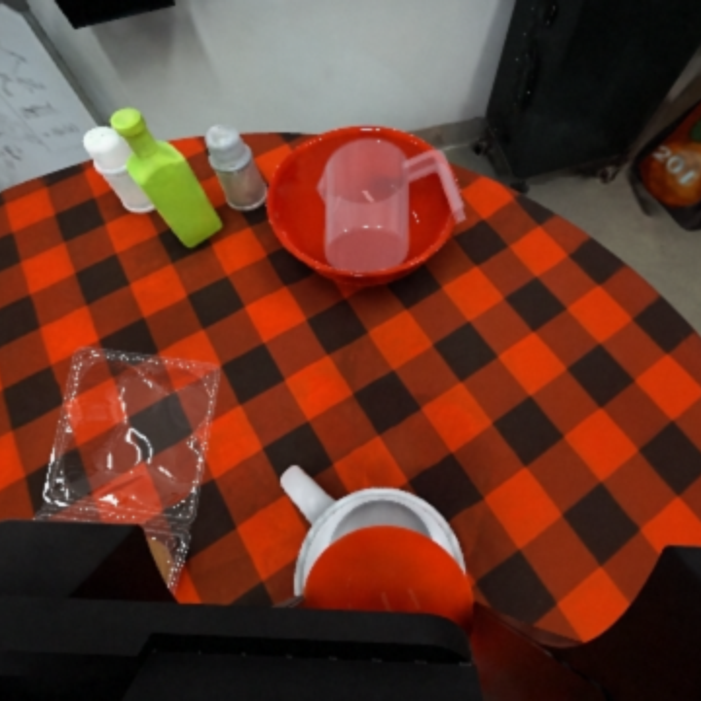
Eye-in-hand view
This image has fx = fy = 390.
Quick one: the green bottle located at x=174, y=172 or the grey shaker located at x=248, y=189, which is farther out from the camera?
The grey shaker.
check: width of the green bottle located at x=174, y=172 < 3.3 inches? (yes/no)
Yes.
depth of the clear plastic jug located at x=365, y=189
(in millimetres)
Approx. 307 millimetres.
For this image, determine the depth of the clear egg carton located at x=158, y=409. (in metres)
Approx. 0.301 metres.
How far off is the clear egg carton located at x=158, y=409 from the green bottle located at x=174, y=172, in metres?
Approx. 0.188 metres.
